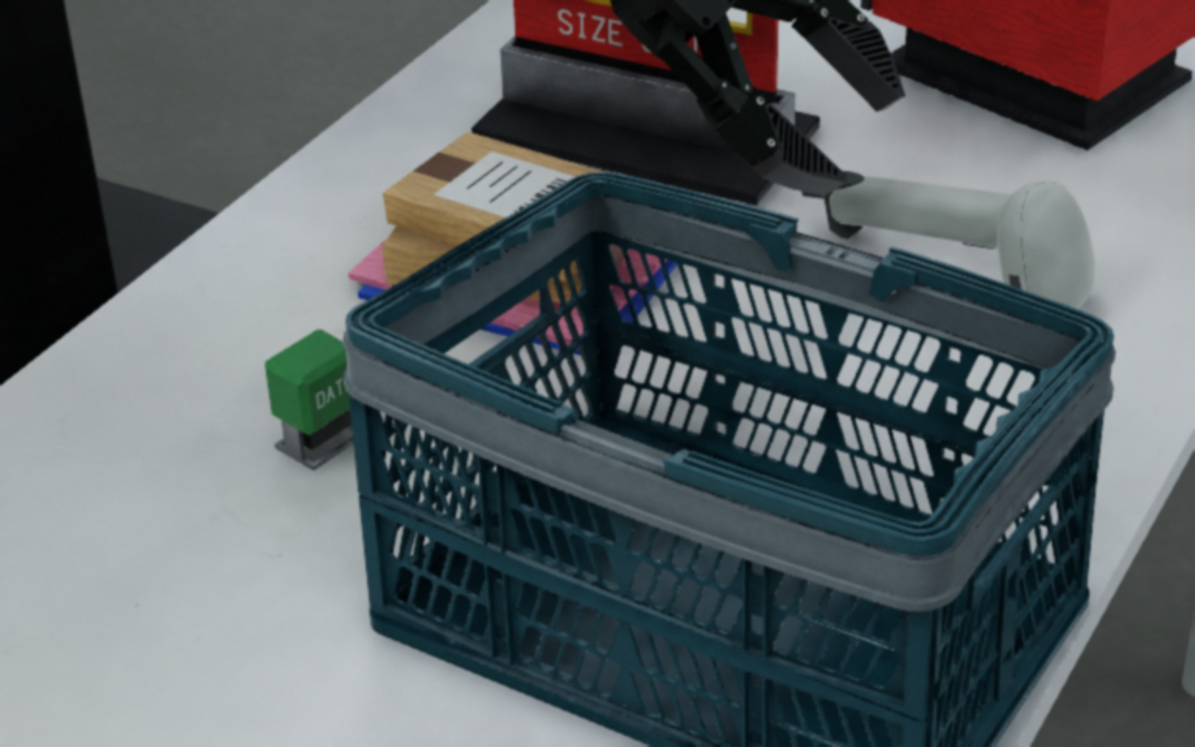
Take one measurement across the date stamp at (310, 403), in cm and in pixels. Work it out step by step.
Physical size: about 7.3 cm
Edge pixels: (303, 338), (318, 468)
Apparent size = sqrt((318 - 303)^2 + (468 - 338)^2) = 131 px
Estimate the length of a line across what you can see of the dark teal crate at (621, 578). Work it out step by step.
Physical size: about 38.6 cm
Edge pixels: (345, 386), (1088, 572)
Apparent size = sqrt((1088 - 345)^2 + (572 - 386)^2) = 766 px
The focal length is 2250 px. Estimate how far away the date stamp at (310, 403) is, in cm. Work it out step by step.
Depth = focal length * physical size / apparent size = 2250 * 7.3 / 131 = 125.4 cm
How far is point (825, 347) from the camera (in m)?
1.15
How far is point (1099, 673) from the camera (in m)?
2.19
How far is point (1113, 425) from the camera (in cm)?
125.5
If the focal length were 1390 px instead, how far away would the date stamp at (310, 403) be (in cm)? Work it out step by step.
Depth = focal length * physical size / apparent size = 1390 * 7.3 / 131 = 77.5 cm
